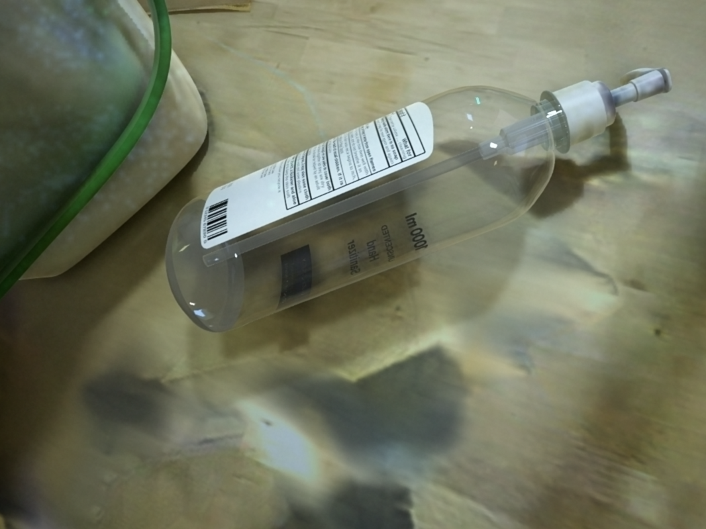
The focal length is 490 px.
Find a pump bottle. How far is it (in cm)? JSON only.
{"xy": [399, 177], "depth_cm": 22.6}
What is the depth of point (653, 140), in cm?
28.8
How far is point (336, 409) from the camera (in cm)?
29.1
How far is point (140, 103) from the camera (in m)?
0.282
